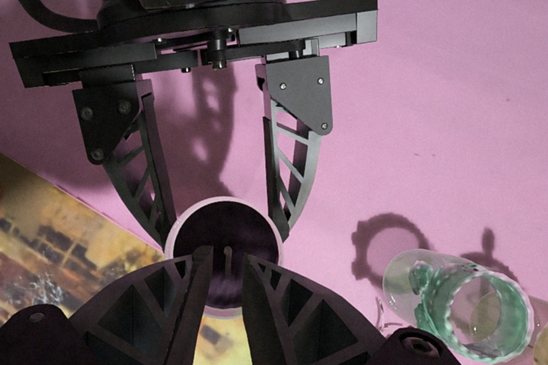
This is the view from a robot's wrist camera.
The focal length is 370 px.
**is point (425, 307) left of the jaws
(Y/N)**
N.

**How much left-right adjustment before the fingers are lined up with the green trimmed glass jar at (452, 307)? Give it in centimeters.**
right by 15.9

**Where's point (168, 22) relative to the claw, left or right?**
left

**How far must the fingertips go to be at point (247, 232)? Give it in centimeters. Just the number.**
2.6

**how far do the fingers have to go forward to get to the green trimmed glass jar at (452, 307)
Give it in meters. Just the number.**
0.134

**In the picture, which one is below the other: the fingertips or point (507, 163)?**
The fingertips.

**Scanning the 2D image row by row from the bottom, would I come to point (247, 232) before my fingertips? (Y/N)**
N.

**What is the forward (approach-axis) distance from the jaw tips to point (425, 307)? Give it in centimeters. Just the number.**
8.5

